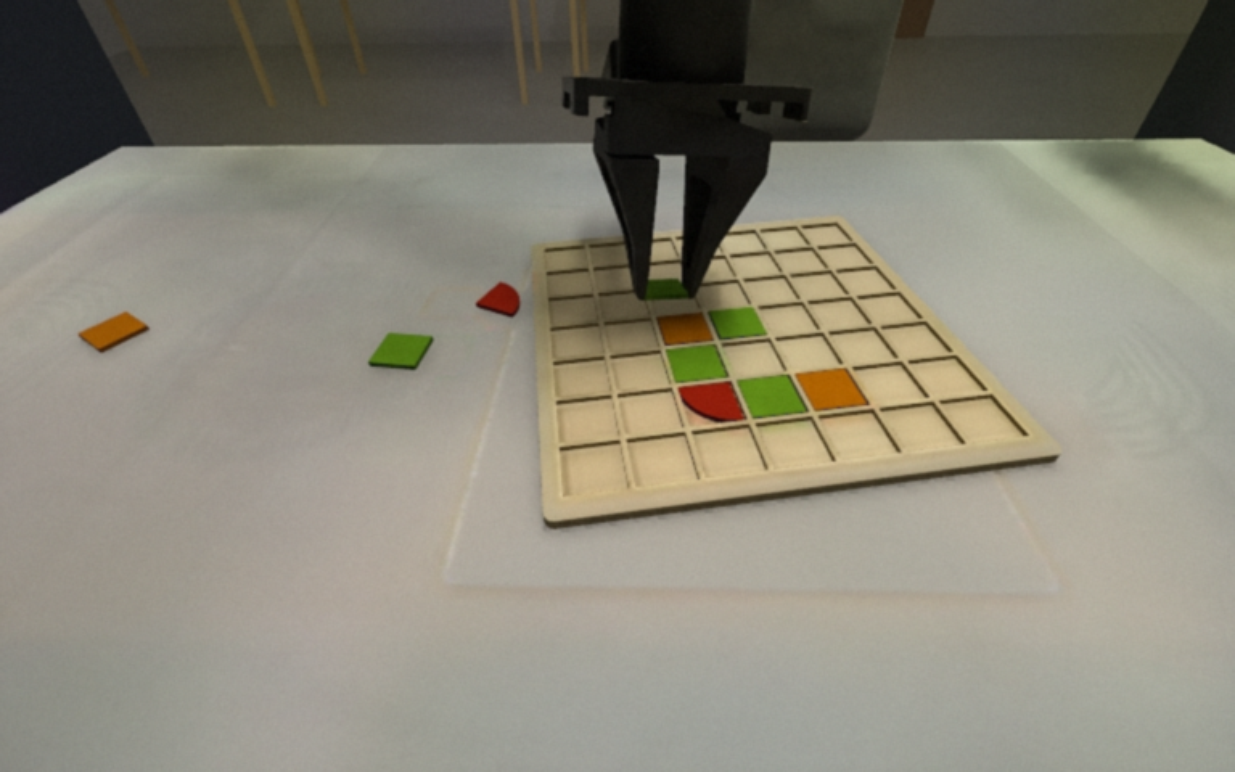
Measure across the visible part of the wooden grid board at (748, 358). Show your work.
Real span ≈ 21.9 cm
Endpoints: (537, 387), (951, 332)
Span in pixels = √((951 − 537)² + (387 − 332)²) = 418 px
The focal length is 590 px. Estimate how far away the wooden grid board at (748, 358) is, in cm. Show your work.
Distance = focal length × real span / span in pixels = 590 × 21.9 / 418 = 30.9 cm
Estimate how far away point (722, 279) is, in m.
0.357
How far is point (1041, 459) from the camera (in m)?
0.251
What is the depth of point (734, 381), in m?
0.288
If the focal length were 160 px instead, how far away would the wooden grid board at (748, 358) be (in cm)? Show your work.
Distance = focal length × real span / span in pixels = 160 × 21.9 / 418 = 8.4 cm
